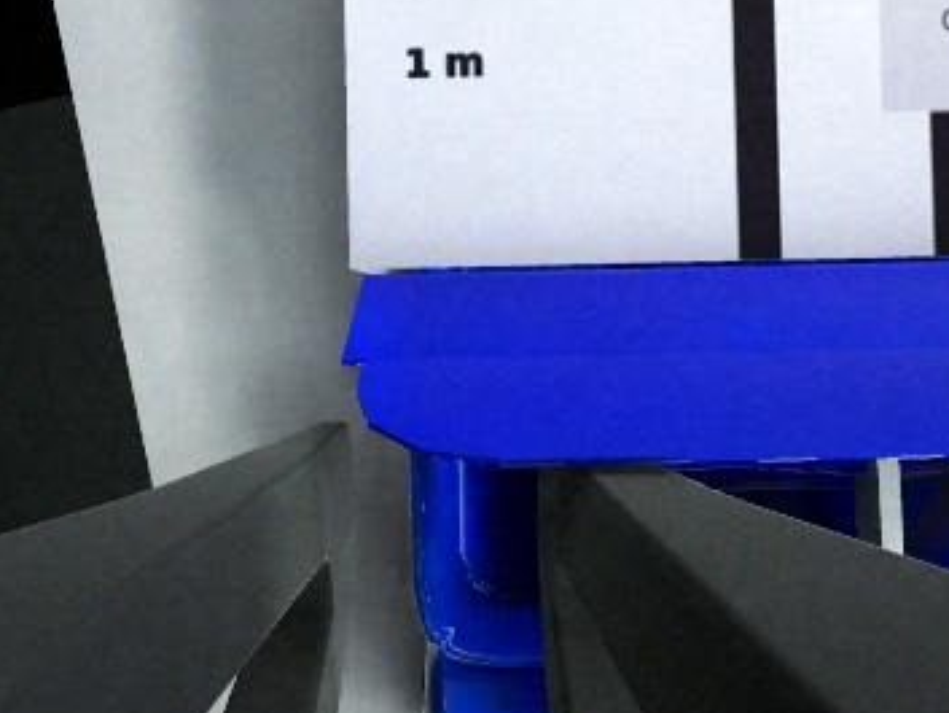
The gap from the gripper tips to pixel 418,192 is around 29 mm.
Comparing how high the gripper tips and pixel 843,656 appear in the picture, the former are higher.
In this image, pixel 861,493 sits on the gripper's right.
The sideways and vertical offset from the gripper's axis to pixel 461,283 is 2 mm to the right and 19 mm up.
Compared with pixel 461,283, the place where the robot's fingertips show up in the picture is lower.
